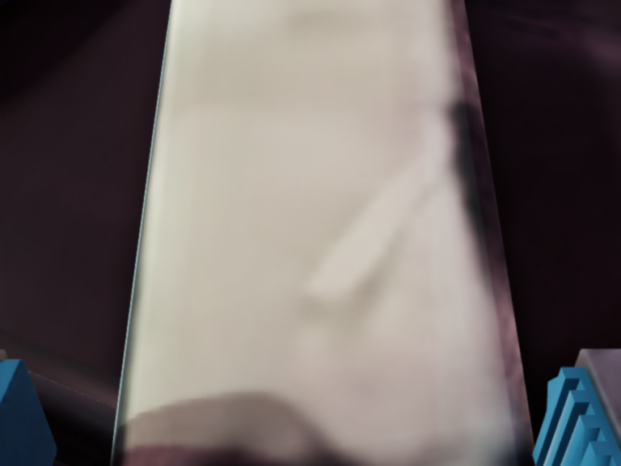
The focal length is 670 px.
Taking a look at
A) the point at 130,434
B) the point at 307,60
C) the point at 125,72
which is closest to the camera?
the point at 130,434

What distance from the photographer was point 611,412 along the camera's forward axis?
0.09 metres

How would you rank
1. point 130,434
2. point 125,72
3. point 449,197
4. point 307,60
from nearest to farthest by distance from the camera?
point 130,434 < point 449,197 < point 307,60 < point 125,72

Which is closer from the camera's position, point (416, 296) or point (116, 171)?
point (416, 296)

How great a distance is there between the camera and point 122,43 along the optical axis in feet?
0.60

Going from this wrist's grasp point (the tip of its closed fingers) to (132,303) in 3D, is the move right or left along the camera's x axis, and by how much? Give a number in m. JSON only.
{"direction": "left", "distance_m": 0.030}

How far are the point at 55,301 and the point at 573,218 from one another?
0.375 feet

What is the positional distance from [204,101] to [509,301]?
74 mm

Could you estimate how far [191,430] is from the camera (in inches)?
4.16

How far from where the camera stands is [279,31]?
0.505ft

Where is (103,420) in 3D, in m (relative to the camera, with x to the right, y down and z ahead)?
(-0.089, 0.080, 0.289)

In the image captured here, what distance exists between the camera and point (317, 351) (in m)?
0.11

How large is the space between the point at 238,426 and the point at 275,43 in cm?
8.6

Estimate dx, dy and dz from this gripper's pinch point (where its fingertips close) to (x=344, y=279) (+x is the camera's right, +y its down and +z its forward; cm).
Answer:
(0.9, -1.7, 1.9)

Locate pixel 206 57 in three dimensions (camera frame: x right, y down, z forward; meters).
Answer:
(-0.023, -0.039, 0.150)

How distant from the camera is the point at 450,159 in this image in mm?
134

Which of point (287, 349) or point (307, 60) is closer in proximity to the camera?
point (287, 349)

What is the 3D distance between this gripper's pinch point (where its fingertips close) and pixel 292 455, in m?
0.009

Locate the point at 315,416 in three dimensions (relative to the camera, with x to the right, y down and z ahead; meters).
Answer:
(0.001, 0.029, 0.107)

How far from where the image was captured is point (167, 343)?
114 millimetres

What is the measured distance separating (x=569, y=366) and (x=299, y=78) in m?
0.08

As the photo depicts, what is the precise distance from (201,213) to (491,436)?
64mm

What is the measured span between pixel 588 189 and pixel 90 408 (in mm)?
213

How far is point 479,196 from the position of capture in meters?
0.13

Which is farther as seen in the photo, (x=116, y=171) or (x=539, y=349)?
(x=116, y=171)

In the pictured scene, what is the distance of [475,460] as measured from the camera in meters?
0.10
